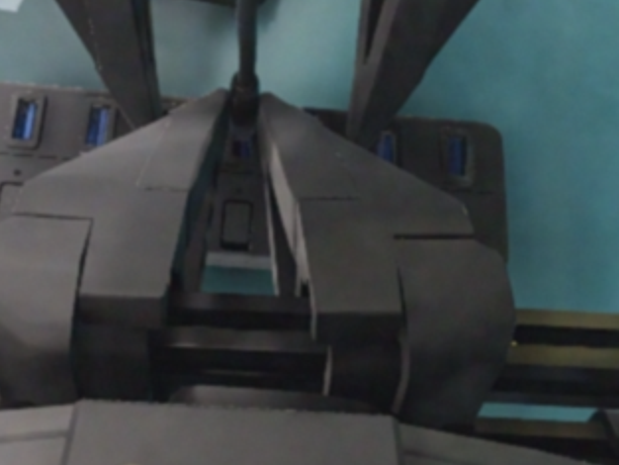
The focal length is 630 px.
Question: i need the depth for the dark grey usb cable at x=248, y=14
(in millimetres) Write numbers in words.
Answer: One hundred two millimetres.

Question: For this image, determine the depth of the black usb plug at x=242, y=121. (in millimetres) Write numbers in words.
Answer: One hundred fifty-four millimetres.

Question: How far into the scene is the point at x=554, y=369, counting from the camera? (in millimetres) Write numbers in words.
Answer: Ninety-one millimetres.

Question: Please estimate how far the dark grey usb cable at x=248, y=14 lies from the point at x=554, y=369. (in millimetres) Write numbers in words.
Answer: Seventy millimetres.

Question: What distance separates the point at x=107, y=151 from the camera? (in millimetres) Write numbers in words.
Answer: One hundred five millimetres.

Question: the depth at the point at x=60, y=117? (in millimetres) Write numbers in words.
Answer: One hundred seventy-two millimetres.

